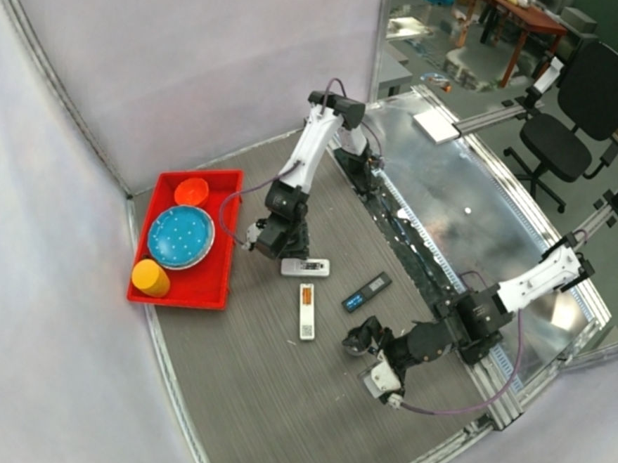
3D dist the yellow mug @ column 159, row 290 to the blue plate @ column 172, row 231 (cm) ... 18.8
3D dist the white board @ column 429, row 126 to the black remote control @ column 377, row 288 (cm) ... 68.8
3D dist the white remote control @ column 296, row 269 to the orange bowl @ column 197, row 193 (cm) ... 42.9
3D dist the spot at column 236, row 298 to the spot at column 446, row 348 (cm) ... 61.4
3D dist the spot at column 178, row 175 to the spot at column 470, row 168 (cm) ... 101.2
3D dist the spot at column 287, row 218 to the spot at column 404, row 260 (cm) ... 40.5
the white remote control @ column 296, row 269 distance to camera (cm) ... 89.8
